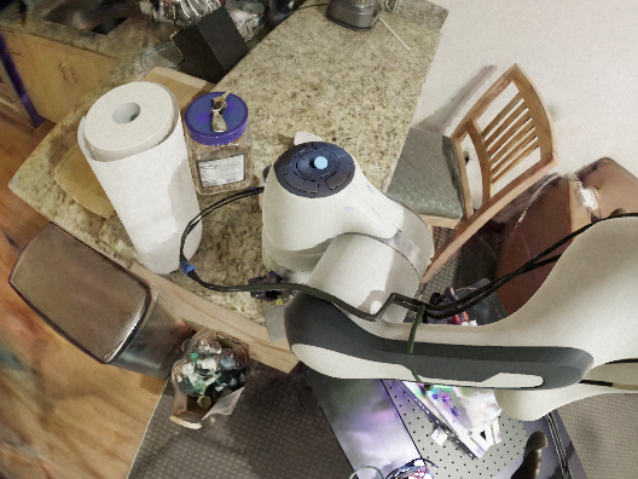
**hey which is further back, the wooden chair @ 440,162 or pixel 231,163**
the wooden chair @ 440,162

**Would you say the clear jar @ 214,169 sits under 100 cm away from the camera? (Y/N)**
Y

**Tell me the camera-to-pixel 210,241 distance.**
67 cm

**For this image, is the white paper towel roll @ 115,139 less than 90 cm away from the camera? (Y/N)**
Y

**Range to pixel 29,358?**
128 cm

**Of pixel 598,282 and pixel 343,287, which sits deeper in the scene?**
pixel 343,287

